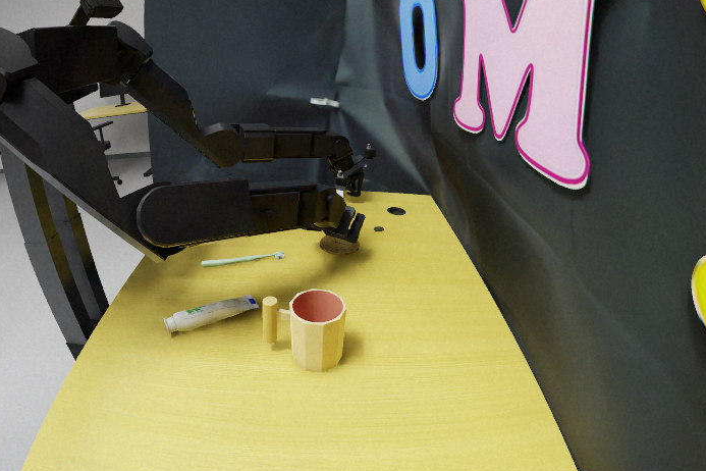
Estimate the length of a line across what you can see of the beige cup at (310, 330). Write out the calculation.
Physical span ≈ 12.6 cm
Edges: (263, 330), (344, 330)
Span in the image = 344 - 263 = 81 px
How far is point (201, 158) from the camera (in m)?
1.528
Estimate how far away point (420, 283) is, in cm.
77.3
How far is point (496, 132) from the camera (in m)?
0.496
